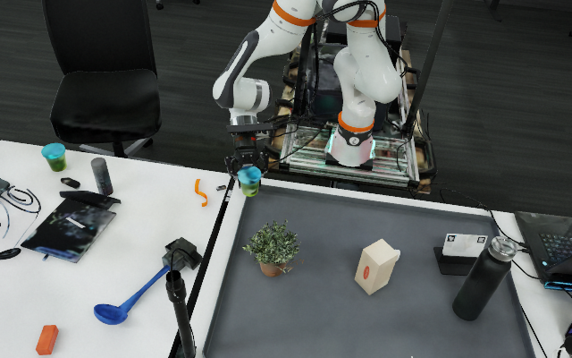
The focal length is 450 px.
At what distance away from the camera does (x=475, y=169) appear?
2878mm

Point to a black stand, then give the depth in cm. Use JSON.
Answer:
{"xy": [458, 267], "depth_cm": 130.5}

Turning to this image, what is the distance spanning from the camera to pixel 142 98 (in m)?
2.238

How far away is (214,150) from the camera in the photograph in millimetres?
2832

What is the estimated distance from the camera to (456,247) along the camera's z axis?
1.297 meters

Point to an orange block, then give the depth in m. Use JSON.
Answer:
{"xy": [50, 336], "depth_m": 1.050}

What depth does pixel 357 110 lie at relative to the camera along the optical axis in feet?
4.829

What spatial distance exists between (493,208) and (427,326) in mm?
1705

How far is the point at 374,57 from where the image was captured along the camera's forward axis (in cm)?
130.9

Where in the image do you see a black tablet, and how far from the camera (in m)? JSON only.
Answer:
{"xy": [81, 231], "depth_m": 1.313}

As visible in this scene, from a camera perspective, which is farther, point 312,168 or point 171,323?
point 312,168

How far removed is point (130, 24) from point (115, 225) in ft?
4.314

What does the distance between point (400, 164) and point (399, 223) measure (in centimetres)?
31.5

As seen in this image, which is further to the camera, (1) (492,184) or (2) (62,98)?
(1) (492,184)

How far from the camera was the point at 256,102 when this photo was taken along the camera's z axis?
53.65 inches

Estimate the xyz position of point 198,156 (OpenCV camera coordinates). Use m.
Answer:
(-0.541, -0.142, 2.783)

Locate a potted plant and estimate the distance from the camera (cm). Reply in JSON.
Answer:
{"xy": [277, 246], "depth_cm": 116.2}

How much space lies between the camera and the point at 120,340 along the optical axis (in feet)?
3.558

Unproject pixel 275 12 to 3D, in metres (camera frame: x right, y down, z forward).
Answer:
(-0.027, -0.436, 1.178)

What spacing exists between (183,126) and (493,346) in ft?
7.732

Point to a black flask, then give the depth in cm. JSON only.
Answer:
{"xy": [482, 278], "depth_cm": 106.7}

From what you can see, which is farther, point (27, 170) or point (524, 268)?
point (27, 170)
